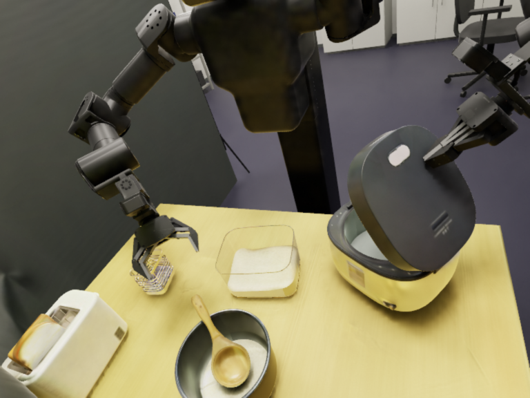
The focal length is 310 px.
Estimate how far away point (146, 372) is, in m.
0.763
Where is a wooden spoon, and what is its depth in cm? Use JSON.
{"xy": [225, 367], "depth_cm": 69.2}
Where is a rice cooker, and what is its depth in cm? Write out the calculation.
Position in the image: (389, 197)
Opposite edges: (348, 191), (464, 244)
Size in the image = √((464 − 348)² + (244 − 191)²) = 128 px
Real size ≈ 25.1 cm
Distance = focal length × real size / size in the image = 310 × 25.1 / 128 = 60.8 cm
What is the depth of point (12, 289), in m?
1.125
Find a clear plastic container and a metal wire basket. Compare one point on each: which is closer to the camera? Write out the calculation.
Clear plastic container: at (266, 283), depth ≈ 78.5 cm
Metal wire basket: at (165, 278), depth ≈ 97.5 cm
Depths: 78.5 < 97.5
Answer: clear plastic container
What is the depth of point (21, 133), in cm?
124.0
